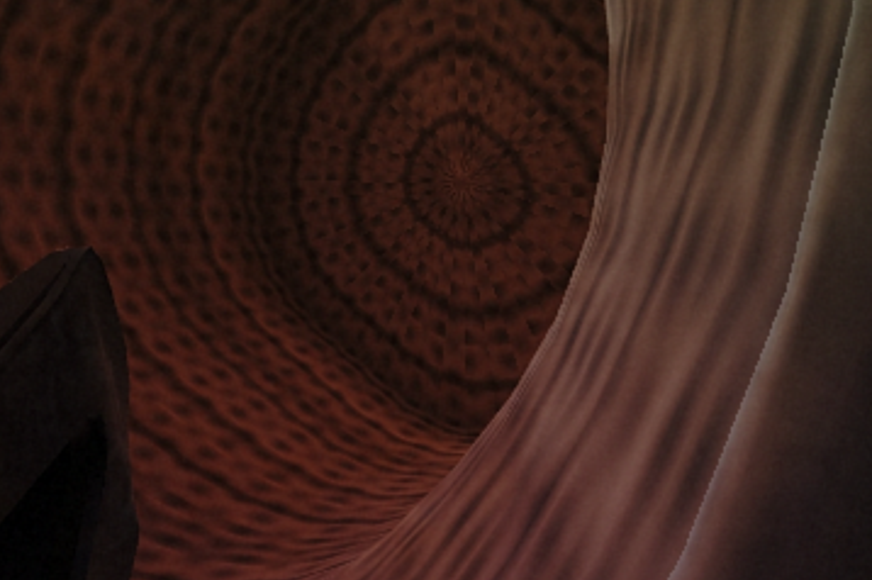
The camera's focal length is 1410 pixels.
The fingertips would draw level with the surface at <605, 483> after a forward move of five centimetres.
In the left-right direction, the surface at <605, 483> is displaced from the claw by one centimetre right.
